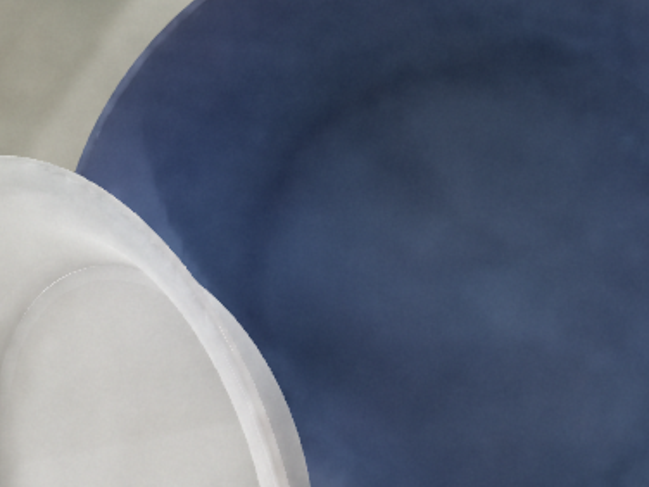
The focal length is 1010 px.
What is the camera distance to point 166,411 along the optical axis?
199 millimetres

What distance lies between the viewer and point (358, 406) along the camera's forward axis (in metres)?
0.28

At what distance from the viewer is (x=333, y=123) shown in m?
0.27

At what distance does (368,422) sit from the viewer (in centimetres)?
27.8

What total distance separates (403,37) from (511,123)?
0.04m

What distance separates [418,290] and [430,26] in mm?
69

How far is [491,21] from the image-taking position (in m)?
0.25

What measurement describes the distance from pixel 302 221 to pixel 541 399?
0.258 feet

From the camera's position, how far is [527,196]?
25.9 centimetres

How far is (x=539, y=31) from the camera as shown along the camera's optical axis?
245mm

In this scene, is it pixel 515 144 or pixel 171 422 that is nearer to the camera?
pixel 171 422

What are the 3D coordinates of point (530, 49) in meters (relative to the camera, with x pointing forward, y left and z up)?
(0.250, -0.050, 0.048)

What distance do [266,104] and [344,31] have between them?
0.03 m

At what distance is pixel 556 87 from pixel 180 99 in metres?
0.09

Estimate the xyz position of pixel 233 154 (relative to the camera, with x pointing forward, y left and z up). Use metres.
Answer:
(0.270, 0.024, 0.024)

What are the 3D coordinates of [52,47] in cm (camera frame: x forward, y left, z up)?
(30.3, 8.3, 6.0)

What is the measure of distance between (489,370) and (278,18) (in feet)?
0.34

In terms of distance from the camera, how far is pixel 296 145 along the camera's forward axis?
27.5 centimetres

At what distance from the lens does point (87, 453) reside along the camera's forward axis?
8.44 inches
